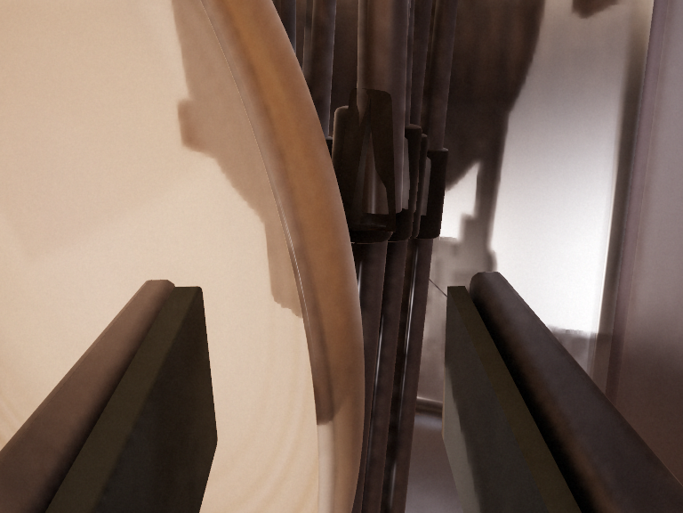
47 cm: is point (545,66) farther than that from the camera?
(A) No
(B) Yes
A
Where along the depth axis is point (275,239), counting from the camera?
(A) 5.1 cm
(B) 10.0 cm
B
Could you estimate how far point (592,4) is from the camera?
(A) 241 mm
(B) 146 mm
A
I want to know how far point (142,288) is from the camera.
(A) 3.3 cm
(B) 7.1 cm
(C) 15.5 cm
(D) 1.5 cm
B
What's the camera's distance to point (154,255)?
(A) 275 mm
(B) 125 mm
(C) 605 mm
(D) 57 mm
B
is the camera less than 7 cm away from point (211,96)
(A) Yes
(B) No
B
